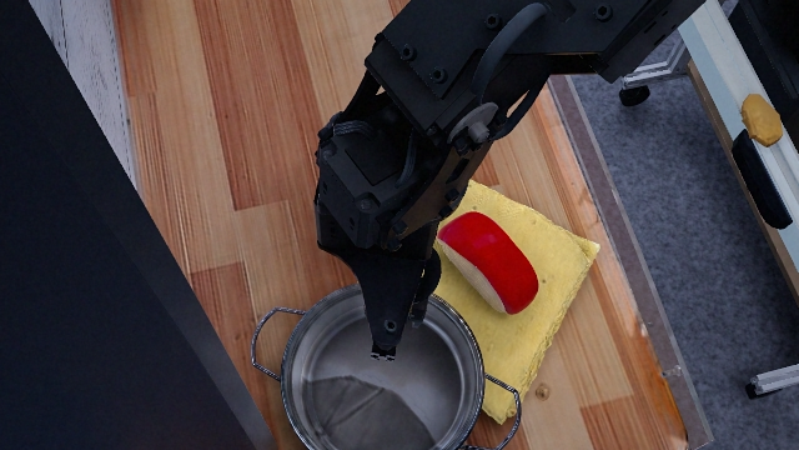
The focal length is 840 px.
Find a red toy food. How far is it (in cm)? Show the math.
Position in the image: (481, 235)
Endpoints: (454, 218), (528, 305)
Size in pixels = √((528 - 454)² + (305 - 218)²) = 114 px
Actual size ≈ 5.9 cm
Depth = focal length · actual size / size in pixels = 840 · 5.9 / 114 = 43.5 cm
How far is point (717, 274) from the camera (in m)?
1.115
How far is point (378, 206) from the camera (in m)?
0.273
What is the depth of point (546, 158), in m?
0.493
